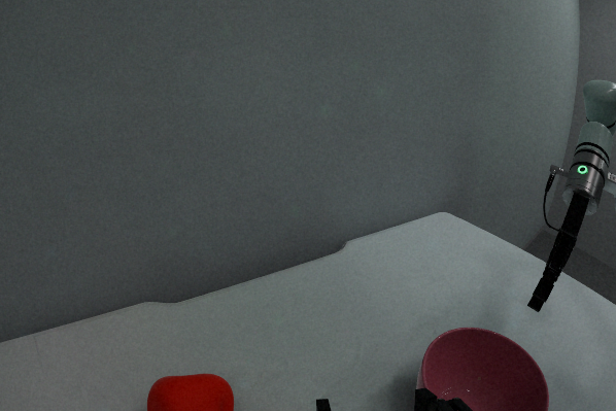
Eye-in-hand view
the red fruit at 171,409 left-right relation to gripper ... left
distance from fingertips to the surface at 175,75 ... 0.390 m
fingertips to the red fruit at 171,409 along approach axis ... 0.011 m
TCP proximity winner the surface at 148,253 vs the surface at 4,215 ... the surface at 148,253
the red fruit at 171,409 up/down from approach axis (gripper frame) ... down 0.013 m
